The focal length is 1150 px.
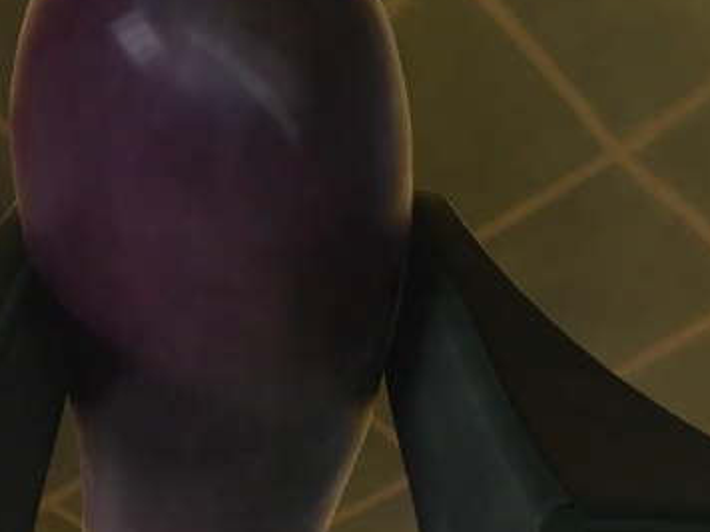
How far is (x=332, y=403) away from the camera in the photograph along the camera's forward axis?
0.128 meters

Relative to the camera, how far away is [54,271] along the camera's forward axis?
0.385 feet

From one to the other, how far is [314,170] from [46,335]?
0.142ft

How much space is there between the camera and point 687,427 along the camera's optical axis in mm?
102

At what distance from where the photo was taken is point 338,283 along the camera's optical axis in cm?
11.3

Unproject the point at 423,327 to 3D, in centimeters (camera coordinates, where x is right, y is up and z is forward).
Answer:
(0.7, -0.7, 13.0)

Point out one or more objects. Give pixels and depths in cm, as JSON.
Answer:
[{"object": "purple eggplant", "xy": [238, 331], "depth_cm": 11.4}]

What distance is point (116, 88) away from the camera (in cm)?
9.9

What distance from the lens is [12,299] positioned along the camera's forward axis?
116 millimetres

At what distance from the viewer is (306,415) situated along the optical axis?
0.419ft

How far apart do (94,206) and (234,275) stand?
15mm

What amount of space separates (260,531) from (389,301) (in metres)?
0.041

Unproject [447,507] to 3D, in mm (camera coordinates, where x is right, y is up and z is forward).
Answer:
(9, -24, 121)

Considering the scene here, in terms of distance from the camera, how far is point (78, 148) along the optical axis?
0.341 feet
